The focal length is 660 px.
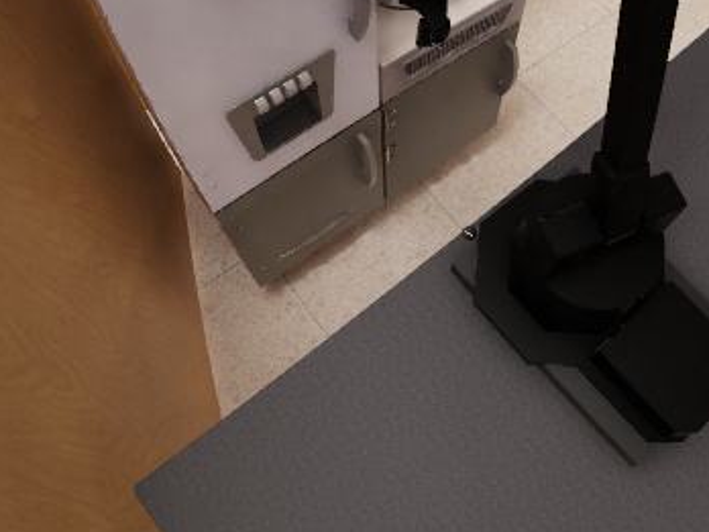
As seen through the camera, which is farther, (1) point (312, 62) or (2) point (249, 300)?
(2) point (249, 300)

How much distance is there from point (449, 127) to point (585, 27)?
0.54 meters

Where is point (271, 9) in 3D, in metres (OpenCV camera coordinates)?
(-0.080, -0.228, 0.562)

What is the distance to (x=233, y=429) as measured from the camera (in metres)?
0.49

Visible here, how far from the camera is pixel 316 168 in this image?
2.842 feet

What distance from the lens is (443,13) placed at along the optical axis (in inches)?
22.31

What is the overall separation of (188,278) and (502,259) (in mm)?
729

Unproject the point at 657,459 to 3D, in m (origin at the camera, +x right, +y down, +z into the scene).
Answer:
(0.224, 0.158, 0.458)

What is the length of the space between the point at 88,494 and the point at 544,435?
37.5 centimetres

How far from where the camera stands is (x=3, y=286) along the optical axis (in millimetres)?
463

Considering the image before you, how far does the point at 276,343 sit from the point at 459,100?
50.6cm

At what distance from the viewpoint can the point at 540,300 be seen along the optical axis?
0.45 meters

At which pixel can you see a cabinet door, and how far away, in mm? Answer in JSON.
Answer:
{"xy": [461, 109], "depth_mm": 998}

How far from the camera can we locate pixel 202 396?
996 millimetres

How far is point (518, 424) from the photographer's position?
478 mm

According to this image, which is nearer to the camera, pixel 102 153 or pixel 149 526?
pixel 149 526

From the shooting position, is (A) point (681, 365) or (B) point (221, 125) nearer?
(A) point (681, 365)

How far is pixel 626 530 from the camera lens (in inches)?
17.42
